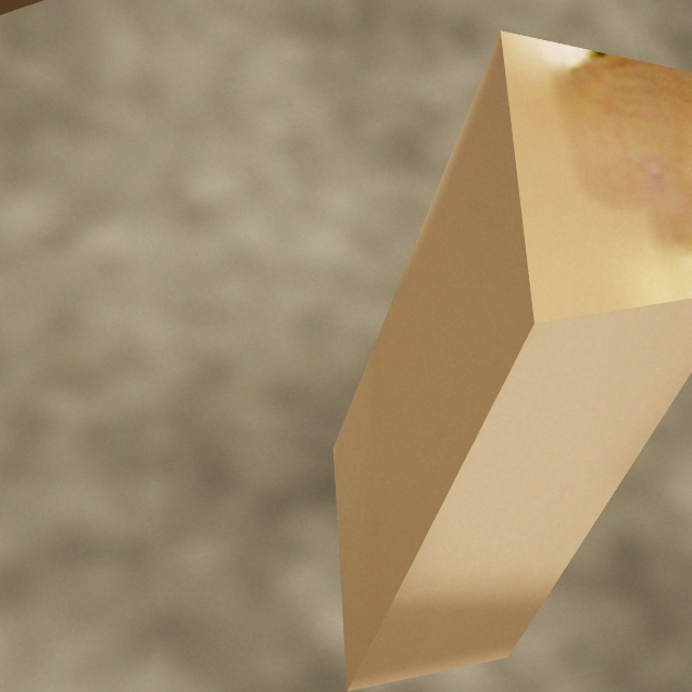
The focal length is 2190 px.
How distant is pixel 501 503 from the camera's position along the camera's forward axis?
41.29 inches

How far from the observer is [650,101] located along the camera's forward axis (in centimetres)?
97.2

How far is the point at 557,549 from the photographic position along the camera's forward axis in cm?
112.3

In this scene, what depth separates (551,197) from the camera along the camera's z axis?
3.058ft

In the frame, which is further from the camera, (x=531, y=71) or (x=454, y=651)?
(x=454, y=651)

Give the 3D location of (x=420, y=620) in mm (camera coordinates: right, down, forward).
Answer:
(40, 145, 1154)

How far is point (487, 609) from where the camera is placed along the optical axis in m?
1.169

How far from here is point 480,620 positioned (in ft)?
3.874

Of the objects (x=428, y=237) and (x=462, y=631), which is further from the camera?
(x=462, y=631)

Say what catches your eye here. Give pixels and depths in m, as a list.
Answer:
- tall brown box (457, 403): 1.011 m

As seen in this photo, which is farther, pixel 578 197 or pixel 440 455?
pixel 440 455

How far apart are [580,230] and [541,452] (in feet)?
0.426

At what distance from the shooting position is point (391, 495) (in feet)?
3.724

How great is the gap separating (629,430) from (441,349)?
3.88 inches

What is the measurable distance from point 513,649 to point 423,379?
0.741 ft

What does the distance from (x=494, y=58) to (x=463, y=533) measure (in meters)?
0.237

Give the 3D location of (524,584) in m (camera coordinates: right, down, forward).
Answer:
(0.094, 0.126, 1.153)

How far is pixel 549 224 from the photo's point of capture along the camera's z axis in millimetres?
924
